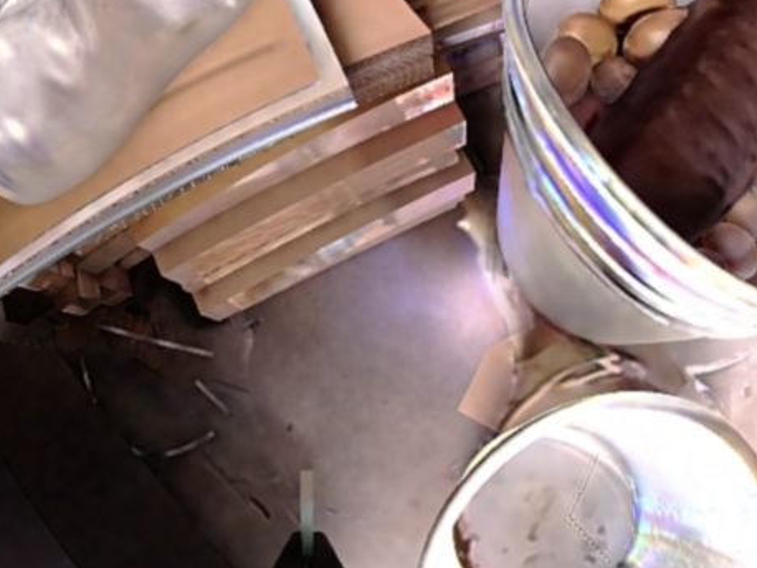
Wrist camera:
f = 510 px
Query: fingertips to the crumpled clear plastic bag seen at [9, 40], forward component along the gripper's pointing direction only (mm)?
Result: 172
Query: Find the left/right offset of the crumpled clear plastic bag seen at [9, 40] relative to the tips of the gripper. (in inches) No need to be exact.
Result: left: 6
